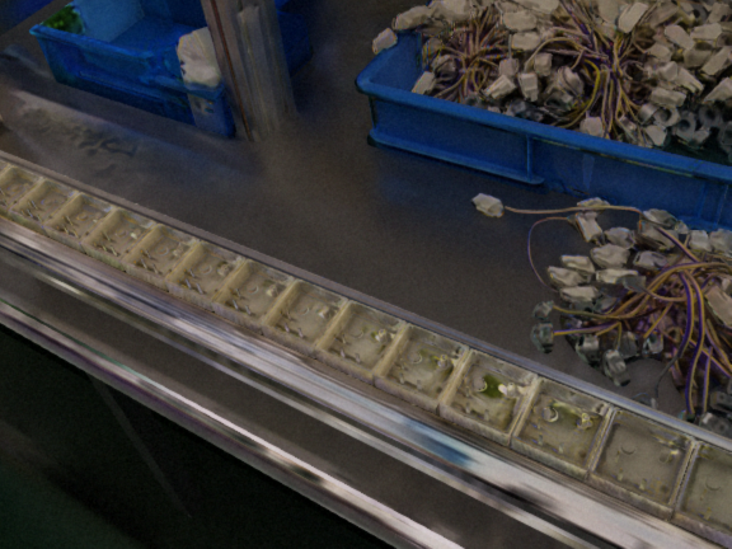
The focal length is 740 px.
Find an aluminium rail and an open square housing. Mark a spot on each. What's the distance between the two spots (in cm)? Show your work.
Aluminium rail: pixel (435, 441), depth ≈ 50.6 cm
Open square housing: pixel (491, 381), depth ≈ 52.9 cm
Difference in the image plane ≈ 5.7 cm
Depth difference = 52.9 - 50.6 = 2.3 cm
Total distance = √(difference in the image plane² + depth difference²) = √(5.7² + 2.3²) = 6.1 cm
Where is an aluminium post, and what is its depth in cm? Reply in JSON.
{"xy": [240, 52], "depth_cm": 86.0}
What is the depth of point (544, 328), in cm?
65.9
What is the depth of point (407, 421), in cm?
52.0
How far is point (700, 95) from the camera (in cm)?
80.1
